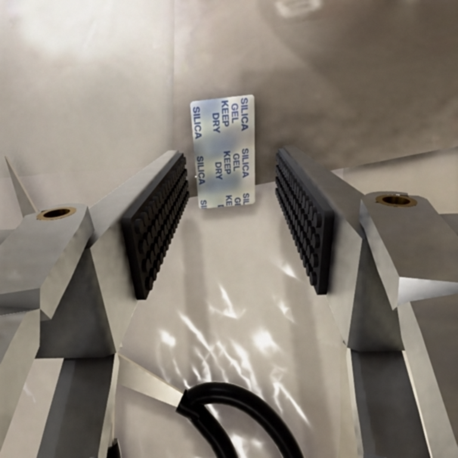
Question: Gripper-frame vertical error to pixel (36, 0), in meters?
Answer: up by 0.07 meters

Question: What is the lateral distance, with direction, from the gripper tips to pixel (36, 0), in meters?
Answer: left by 0.10 meters

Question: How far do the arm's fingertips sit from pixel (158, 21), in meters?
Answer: 0.09 meters

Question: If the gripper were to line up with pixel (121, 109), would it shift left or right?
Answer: left

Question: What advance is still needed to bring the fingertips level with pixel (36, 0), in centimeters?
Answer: 6 centimeters

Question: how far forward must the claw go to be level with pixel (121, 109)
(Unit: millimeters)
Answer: 32 millimeters

